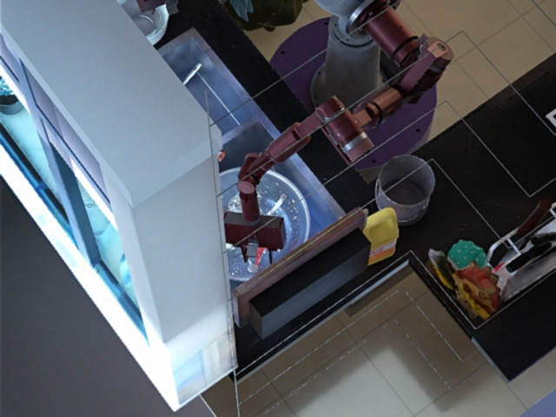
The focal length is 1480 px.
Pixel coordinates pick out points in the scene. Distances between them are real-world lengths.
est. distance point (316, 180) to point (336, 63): 0.52 m
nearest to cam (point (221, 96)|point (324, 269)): Point (324, 269)
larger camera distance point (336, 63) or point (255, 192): Point (336, 63)
